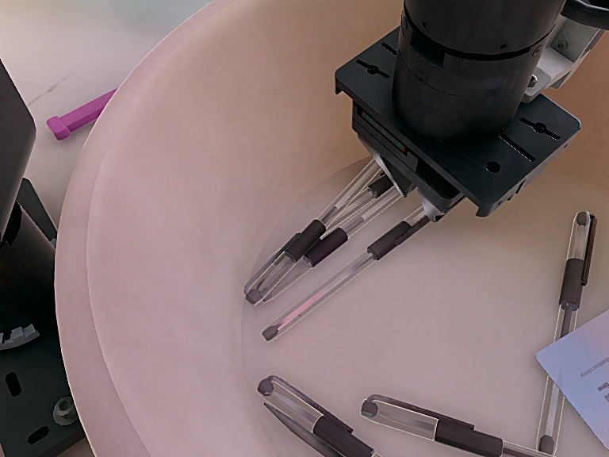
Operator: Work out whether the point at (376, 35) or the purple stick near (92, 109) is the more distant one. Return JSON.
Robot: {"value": "purple stick near (92, 109)"}
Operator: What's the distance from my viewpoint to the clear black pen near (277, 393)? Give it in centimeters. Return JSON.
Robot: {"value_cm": 27.7}
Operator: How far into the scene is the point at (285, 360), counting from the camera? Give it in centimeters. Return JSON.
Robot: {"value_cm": 30.0}
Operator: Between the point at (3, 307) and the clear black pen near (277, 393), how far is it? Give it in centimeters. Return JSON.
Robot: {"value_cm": 14.9}
